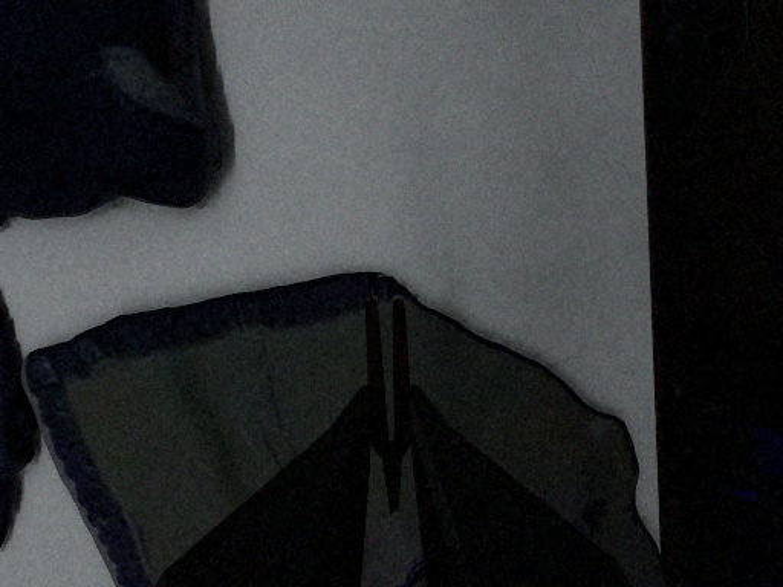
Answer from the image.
Want to know: point [607, 476] or point [184, 401], nearer the gripper tips?
Point [184, 401]
Is point [251, 366] beyond where the jaws end up after a 100 mm advance along their pointing direction? (Y/N)
N
How far apart sideways are the gripper tips and point [251, 366], and in what direction?
Left: 80 mm
